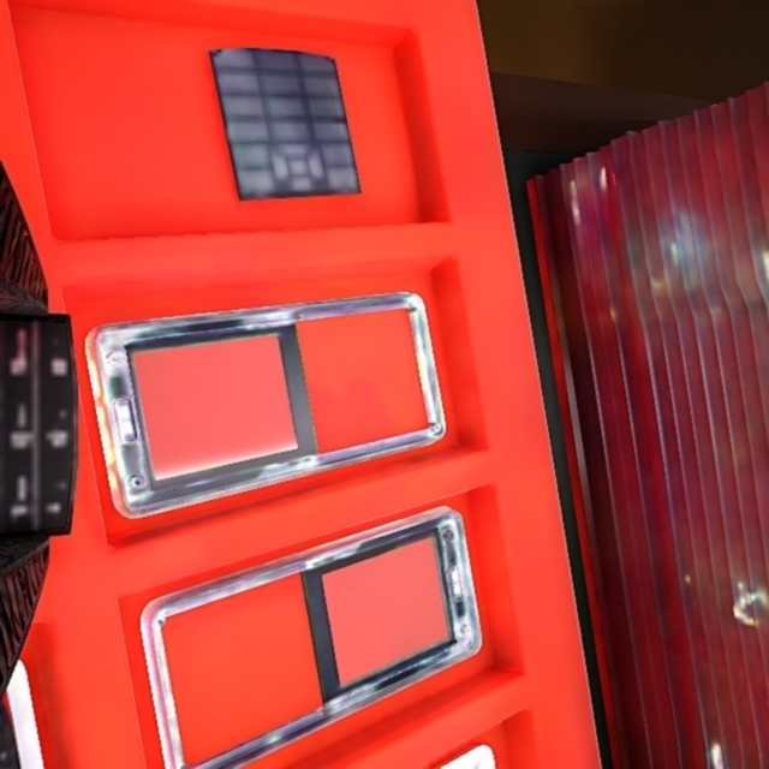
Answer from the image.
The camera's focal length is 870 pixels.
Which one is the hand closer to, the phone housing @ <225, 399> or the grey keypad @ <285, 114>?

phone housing

